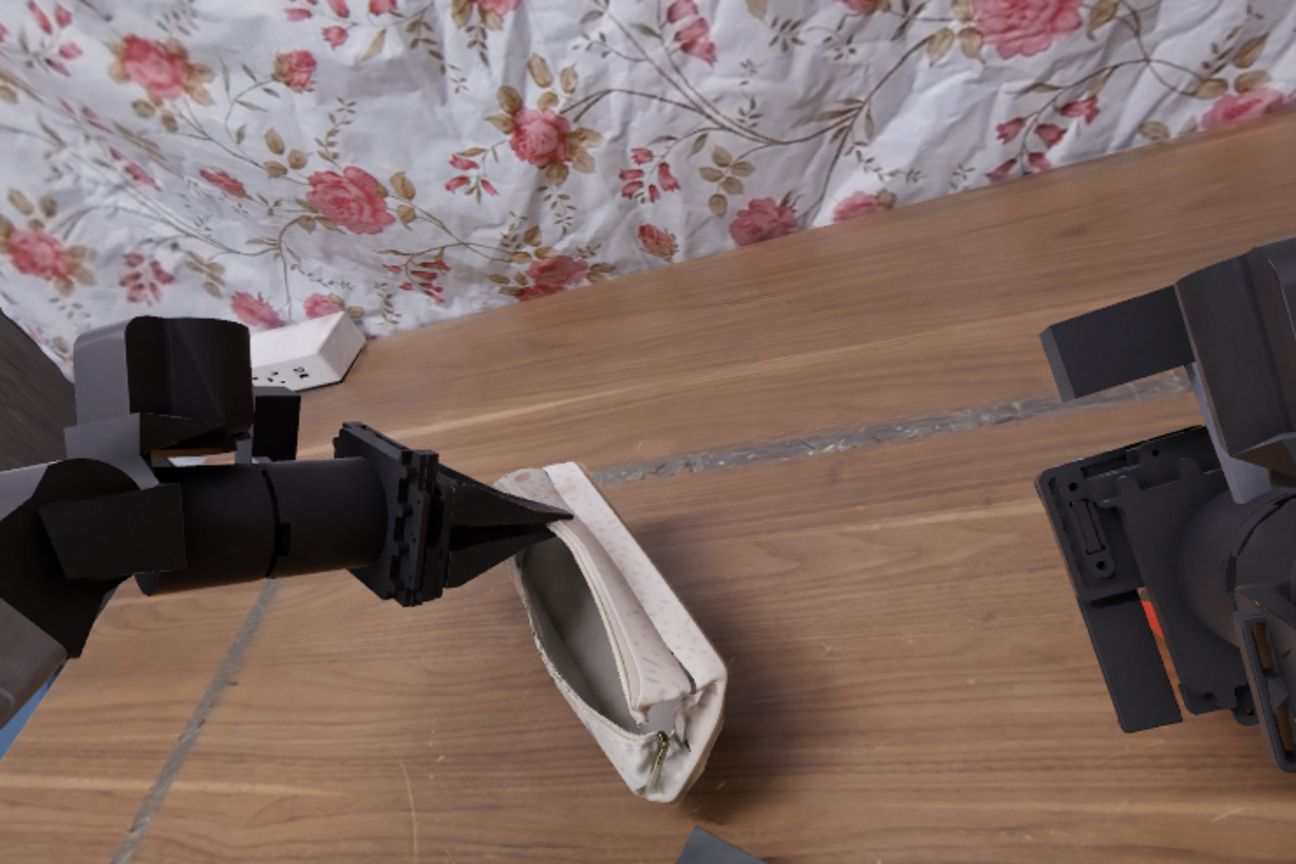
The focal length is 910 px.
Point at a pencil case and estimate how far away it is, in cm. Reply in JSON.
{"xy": [625, 623], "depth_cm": 44.6}
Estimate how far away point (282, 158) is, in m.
0.81
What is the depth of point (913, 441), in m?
0.61
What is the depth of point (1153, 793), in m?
0.41
